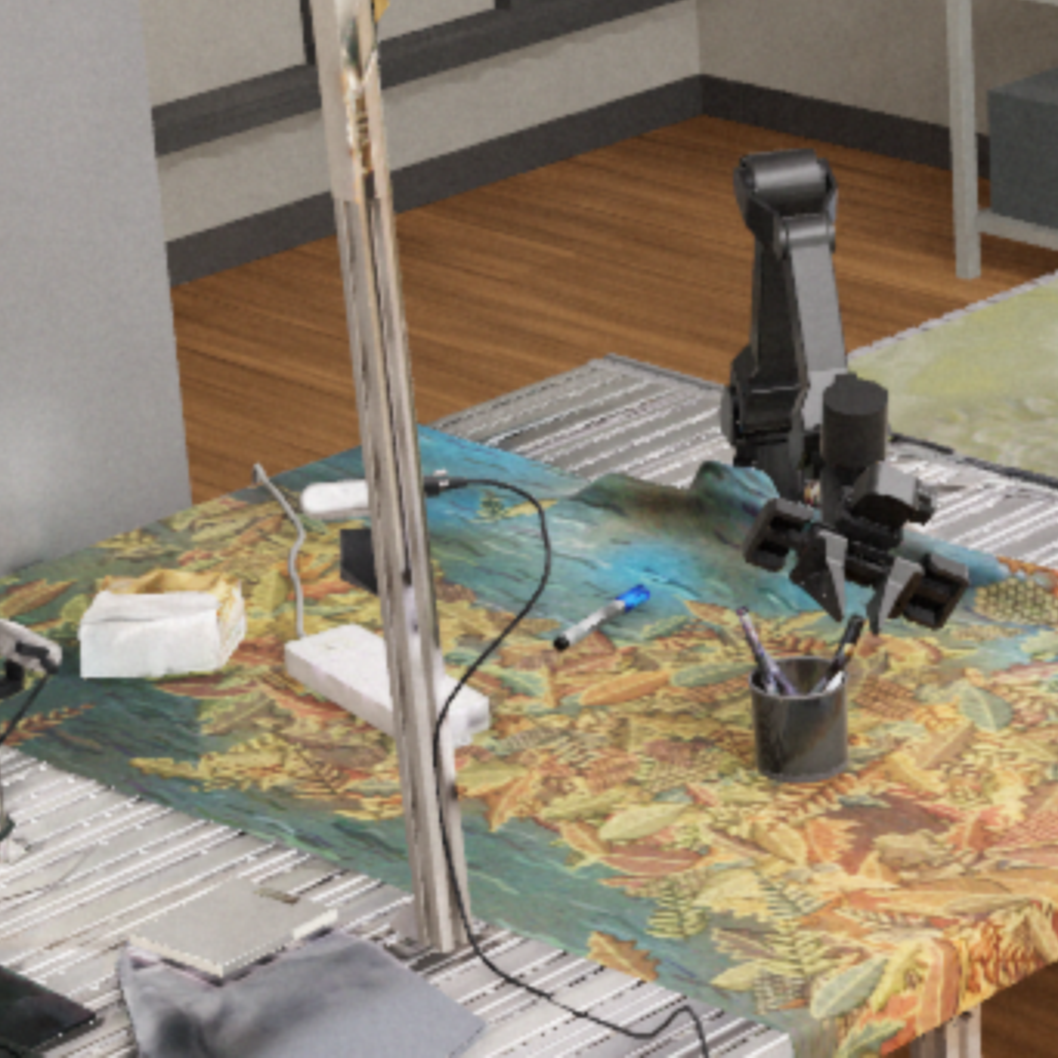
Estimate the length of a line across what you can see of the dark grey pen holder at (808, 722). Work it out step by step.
Physical size ≈ 7.9 cm
Opposite edges: (752, 721), (847, 717)
Size in pixels = √((847 − 752)² + (721 − 717)²) = 95 px
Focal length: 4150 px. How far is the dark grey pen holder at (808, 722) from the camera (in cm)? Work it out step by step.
Depth = focal length × physical size / size in pixels = 4150 × 7.9 / 95 = 345.1 cm
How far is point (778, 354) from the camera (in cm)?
384.2
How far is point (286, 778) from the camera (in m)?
3.507
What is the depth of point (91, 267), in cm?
400.3
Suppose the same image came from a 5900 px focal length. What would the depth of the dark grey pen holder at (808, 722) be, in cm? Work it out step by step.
Depth = focal length × physical size / size in pixels = 5900 × 7.9 / 95 = 490.6 cm
